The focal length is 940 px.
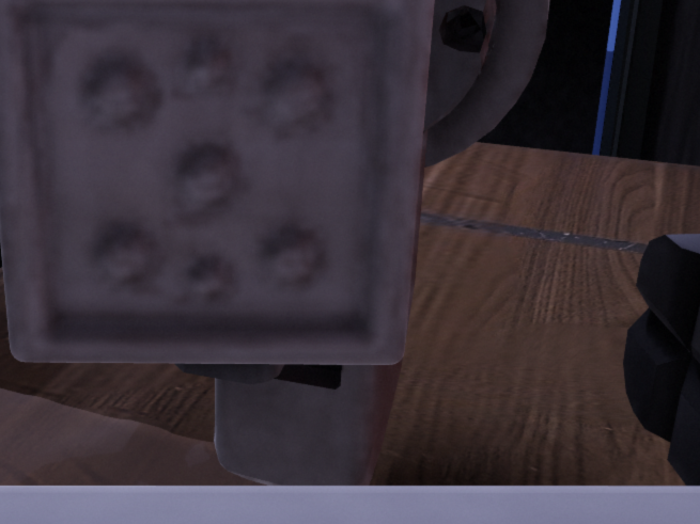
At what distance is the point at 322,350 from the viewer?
123 mm

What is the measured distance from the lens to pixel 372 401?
0.672 feet

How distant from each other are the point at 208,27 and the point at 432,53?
0.419 feet

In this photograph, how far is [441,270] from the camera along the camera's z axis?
2.016 ft

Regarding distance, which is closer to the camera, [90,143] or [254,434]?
[90,143]

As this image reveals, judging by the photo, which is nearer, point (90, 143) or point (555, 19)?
point (90, 143)

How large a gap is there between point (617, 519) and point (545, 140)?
1.984 m

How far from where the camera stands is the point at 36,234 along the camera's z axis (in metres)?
0.113

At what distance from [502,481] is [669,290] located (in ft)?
1.131

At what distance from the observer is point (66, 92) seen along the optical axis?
0.354 ft

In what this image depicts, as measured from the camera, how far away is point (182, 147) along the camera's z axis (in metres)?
0.112

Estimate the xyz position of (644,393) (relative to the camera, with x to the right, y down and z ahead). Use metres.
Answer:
(0.026, 0.012, 0.088)

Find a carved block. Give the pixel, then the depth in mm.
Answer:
[264,187], 115 mm

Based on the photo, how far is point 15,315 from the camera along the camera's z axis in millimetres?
116

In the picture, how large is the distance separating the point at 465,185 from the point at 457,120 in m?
0.528

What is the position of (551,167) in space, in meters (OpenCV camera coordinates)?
(0.169, -0.082, 0.828)

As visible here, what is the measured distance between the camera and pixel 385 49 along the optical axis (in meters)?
0.110

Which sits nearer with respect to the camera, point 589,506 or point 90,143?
point 589,506
